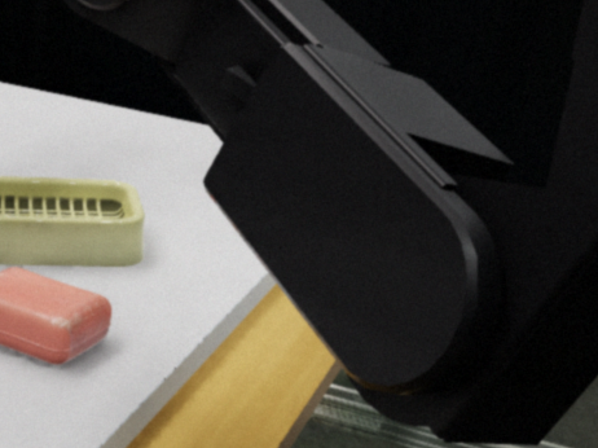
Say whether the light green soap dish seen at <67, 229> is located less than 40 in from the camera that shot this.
yes
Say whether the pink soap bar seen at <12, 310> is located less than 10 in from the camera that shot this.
no
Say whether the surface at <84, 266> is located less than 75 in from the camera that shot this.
yes
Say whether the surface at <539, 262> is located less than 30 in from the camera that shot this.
yes
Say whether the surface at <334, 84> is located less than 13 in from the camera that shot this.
no
